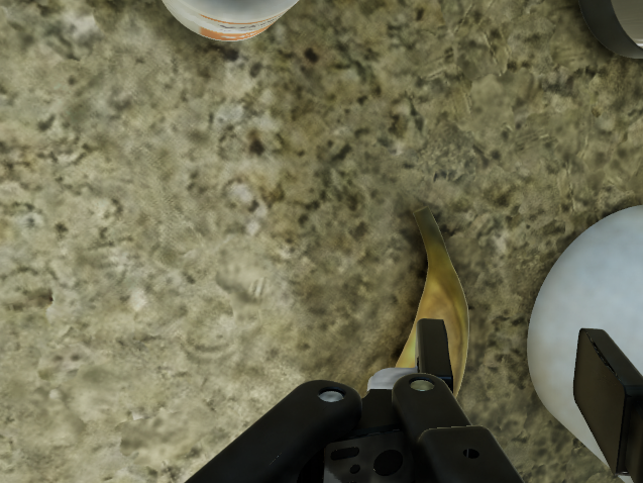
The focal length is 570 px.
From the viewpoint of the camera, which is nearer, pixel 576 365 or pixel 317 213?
pixel 576 365

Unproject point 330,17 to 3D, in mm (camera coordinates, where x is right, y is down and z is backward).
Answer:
(4, -92, -233)

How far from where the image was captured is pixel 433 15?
24.1 centimetres

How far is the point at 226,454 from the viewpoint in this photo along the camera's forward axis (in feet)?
0.315

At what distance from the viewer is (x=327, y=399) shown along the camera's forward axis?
0.113 m

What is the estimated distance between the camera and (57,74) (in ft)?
0.723

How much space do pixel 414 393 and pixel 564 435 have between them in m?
0.246

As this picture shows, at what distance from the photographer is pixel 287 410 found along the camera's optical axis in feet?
0.355

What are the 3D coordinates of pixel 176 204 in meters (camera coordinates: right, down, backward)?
(-0.058, -0.015, -0.241)

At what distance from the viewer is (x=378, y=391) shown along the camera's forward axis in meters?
0.126

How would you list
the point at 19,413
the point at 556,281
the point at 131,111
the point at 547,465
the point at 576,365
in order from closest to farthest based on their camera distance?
the point at 576,365
the point at 131,111
the point at 19,413
the point at 556,281
the point at 547,465

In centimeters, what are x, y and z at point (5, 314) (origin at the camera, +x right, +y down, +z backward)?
(-12.2, 2.8, -23.9)

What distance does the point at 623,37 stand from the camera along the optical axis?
0.237 metres

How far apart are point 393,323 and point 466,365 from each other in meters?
0.049

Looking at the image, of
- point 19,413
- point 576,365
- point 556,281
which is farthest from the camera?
point 556,281

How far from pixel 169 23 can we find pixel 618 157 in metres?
0.220

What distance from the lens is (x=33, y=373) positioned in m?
0.247

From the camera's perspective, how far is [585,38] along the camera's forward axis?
0.257 m

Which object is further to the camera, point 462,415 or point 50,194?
point 50,194

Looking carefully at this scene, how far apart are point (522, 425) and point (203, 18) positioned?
10.21 inches

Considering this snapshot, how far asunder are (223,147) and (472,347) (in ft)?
0.514

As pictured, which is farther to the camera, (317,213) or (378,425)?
(317,213)

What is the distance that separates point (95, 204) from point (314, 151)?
0.089 m
